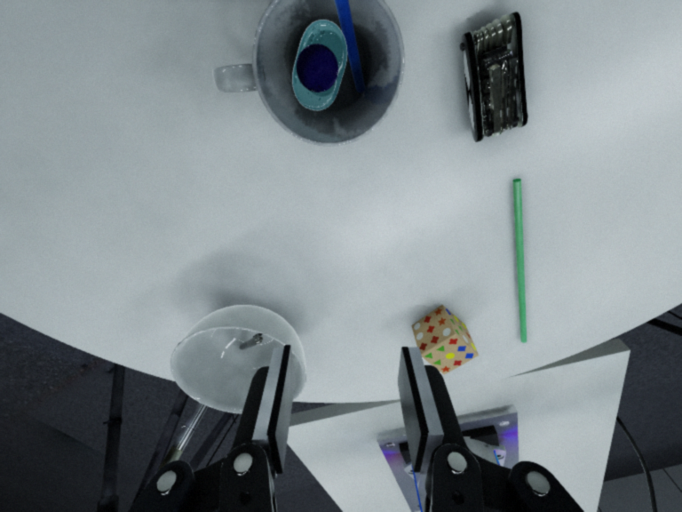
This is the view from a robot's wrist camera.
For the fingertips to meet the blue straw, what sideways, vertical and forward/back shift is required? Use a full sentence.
The fingertips need to go 9 mm right, 104 mm up and 193 mm forward.
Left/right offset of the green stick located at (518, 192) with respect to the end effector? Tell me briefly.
About 182 mm right, I think.
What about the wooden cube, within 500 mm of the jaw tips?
yes
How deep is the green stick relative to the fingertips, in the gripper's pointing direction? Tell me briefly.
Roughly 228 mm.
